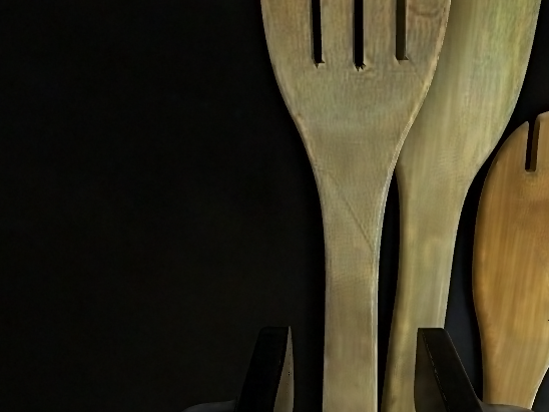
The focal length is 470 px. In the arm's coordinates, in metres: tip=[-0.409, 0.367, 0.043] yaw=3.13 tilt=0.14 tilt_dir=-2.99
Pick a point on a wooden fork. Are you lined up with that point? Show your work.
Wooden fork: at (538, 260)
Where the gripper would land: (328, 286)
Gap right in the image ≈ 0.084 m
Gap up in the image ≈ 0.003 m
Image right, in the arm's axes = (cos(yaw), sin(yaw)) = (cos(3.13), sin(3.13)) = (-1.000, 0.012)
Image up, in the arm's axes = (-sin(yaw), cos(yaw)) = (-0.012, -1.000)
Move = gap right × image right + gap up × image up = 0.084 × (-1.000, 0.012) + 0.003 × (-0.012, -1.000) = (-0.084, -0.002) m
Target = tip + move = (-0.409, 0.367) + (-0.084, -0.002) = (-0.493, 0.365) m
Length of the move = √((-0.084)² + (-0.002)²) = 0.084 m
Lined up (within 0.02 m)? 0.084 ≥ 0.02, so no
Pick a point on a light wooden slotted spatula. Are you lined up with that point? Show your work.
Light wooden slotted spatula: at (339, 125)
Where the gripper would land: (328, 286)
Gap right in the image ≈ 0.004 m
Gap up in the image ≈ 0.055 m
Image right, in the arm's axes = (cos(yaw), sin(yaw)) = (cos(3.13), sin(3.13)) = (-1.000, 0.012)
Image up, in the arm's axes = (-sin(yaw), cos(yaw)) = (-0.012, -1.000)
Move = gap right × image right + gap up × image up = 0.004 × (-1.000, 0.012) + 0.055 × (-0.012, -1.000) = (-0.005, -0.055) m
Target = tip + move = (-0.409, 0.367) + (-0.005, -0.055) = (-0.414, 0.312) m
Length of the move = √((-0.005)² + (-0.055)²) = 0.055 m
Lined up (within 0.02 m)? 0.055 ≥ 0.02, so no
